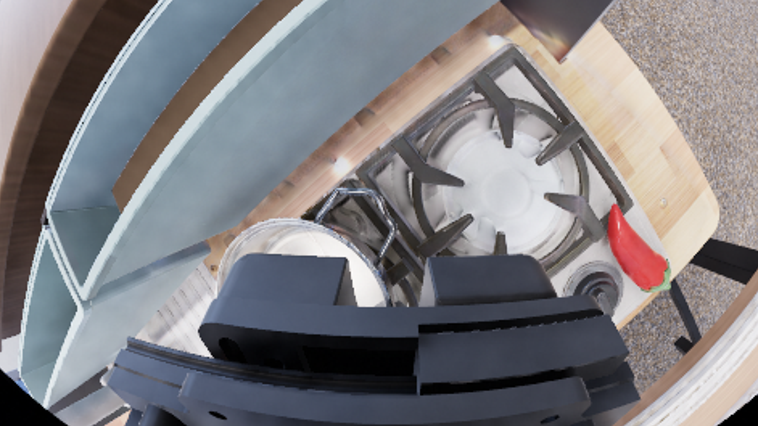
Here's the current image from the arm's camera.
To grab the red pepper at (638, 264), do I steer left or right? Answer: The answer is right.
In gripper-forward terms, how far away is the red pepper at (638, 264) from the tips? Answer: Roughly 1.9 centimeters.
